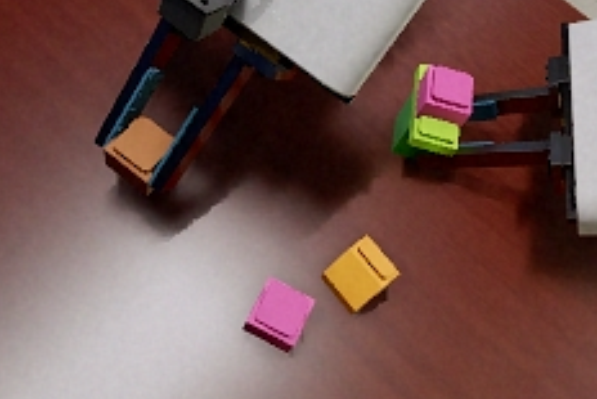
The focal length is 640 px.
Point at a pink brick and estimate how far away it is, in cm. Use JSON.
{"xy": [449, 88], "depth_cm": 42.3}
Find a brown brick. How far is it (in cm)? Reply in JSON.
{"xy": [135, 155], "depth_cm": 35.8}
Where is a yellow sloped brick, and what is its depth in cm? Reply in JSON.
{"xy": [353, 279], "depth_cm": 40.5}
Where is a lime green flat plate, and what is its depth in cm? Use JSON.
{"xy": [443, 132], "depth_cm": 43.0}
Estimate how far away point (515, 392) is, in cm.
41.7
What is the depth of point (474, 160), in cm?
45.1
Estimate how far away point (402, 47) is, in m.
0.526
